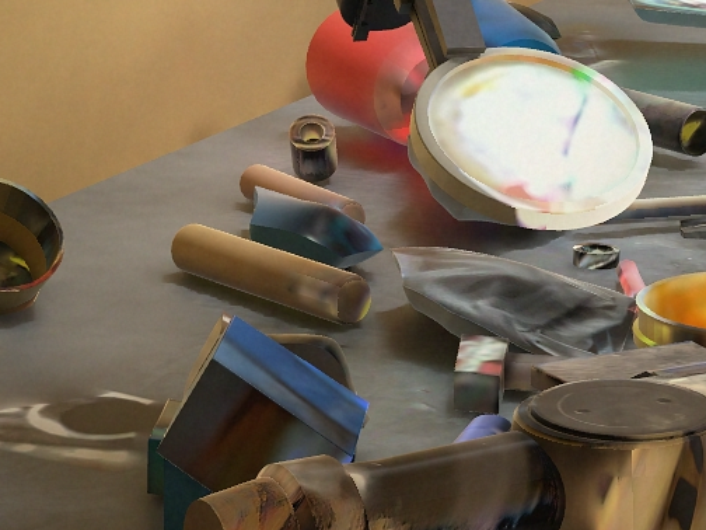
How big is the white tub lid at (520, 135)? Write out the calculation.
Actual size ≈ 11.0 cm
Edges: (413, 105), (648, 172)
Size in the image = √((648 - 413)² + (172 - 105)²) = 244 px
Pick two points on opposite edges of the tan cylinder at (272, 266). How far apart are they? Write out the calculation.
Actual size ≈ 2.9 cm
Edges: (262, 298), (279, 249)
Size in the image = √((279 - 262)² + (298 - 249)²) = 52 px
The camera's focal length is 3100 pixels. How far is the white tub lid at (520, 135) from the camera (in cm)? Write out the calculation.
Depth = focal length · actual size / size in the image = 3100 · 11.0 / 244 = 139.8 cm
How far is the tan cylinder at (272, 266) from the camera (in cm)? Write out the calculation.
Depth = focal length · actual size / size in the image = 3100 · 2.9 / 52 = 172.9 cm
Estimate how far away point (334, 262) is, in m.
1.784
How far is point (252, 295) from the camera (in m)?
1.771
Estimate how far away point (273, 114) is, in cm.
226.8
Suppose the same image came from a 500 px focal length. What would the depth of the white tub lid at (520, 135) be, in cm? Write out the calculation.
Depth = focal length · actual size / size in the image = 500 · 11.0 / 244 = 22.5 cm
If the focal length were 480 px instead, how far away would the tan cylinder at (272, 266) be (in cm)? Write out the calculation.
Depth = focal length · actual size / size in the image = 480 · 2.9 / 52 = 26.8 cm
